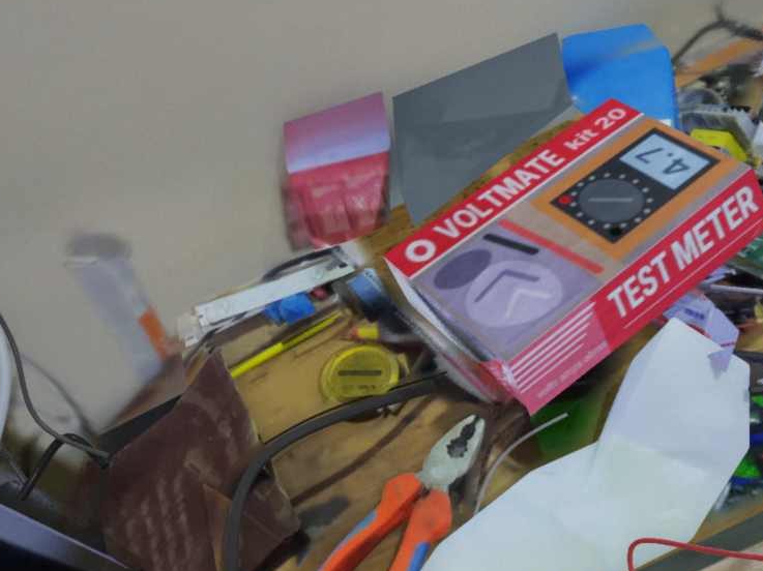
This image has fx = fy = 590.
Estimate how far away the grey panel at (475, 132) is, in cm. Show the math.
Actual size ≈ 15.0 cm
Edges: (397, 164), (570, 95)
Size in pixels = sqrt((570 - 397)^2 + (164 - 95)^2) = 186 px
Distance from the camera = focal length * actual size / size in pixels = 590 * 15.0 / 186 = 47.6 cm
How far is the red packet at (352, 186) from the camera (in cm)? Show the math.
Actual size ≈ 10.8 cm
Edges: (327, 108), (367, 232)
Size in pixels = sqrt((367 - 327)^2 + (232 - 108)^2) = 130 px
Distance from the camera = focal length * actual size / size in pixels = 590 * 10.8 / 130 = 49.0 cm
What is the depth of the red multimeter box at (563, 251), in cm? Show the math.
Actual size ≈ 20.4 cm
Edges: (451, 340), (701, 142)
Size in pixels = sqrt((701 - 451)^2 + (340 - 142)^2) = 319 px
Distance from the camera = focal length * actual size / size in pixels = 590 * 20.4 / 319 = 37.7 cm
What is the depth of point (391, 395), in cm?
45.4
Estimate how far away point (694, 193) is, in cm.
36.7
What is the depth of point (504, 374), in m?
0.374
